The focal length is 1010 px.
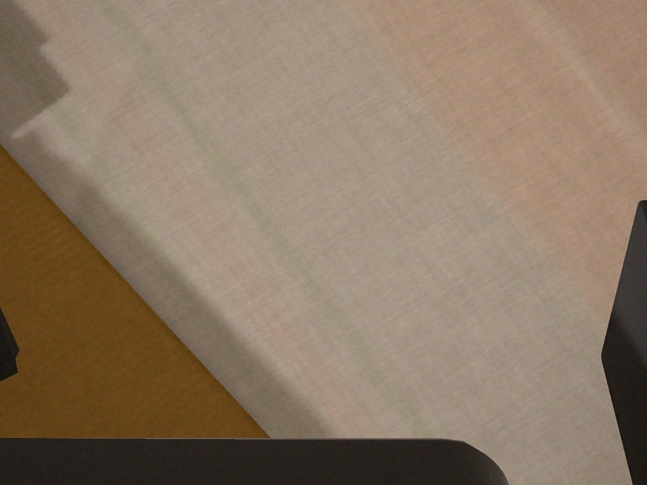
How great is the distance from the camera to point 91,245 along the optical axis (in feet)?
1.475

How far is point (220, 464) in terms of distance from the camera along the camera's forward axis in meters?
0.040

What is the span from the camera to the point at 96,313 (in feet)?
1.410

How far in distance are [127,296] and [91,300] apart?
1.7 centimetres

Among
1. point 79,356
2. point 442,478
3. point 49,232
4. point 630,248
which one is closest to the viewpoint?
point 442,478

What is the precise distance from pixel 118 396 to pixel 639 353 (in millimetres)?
331

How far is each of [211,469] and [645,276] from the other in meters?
0.076

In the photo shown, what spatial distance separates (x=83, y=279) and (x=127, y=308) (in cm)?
2.2

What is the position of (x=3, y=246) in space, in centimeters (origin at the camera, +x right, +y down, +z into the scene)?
(-13.3, 0.2, 42.5)

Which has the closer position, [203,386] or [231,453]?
[231,453]

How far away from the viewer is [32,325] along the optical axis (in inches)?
16.15

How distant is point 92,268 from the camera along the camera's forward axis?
44.3 cm

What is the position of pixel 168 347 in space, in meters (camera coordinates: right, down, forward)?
(-0.067, 0.046, 0.439)

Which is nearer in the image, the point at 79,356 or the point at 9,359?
the point at 9,359

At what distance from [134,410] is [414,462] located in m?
0.386

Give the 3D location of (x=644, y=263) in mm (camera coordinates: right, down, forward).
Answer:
(34, 2, 105)

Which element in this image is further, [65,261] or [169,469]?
[65,261]

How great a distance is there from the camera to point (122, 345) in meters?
0.427

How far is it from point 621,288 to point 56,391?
0.321 metres

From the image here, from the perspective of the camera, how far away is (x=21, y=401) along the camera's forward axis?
0.389m

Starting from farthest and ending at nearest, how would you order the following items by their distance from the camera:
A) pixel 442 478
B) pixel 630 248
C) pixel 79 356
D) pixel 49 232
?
pixel 49 232 → pixel 79 356 → pixel 630 248 → pixel 442 478

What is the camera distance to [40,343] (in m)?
0.407

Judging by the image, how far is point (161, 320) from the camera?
0.445 metres
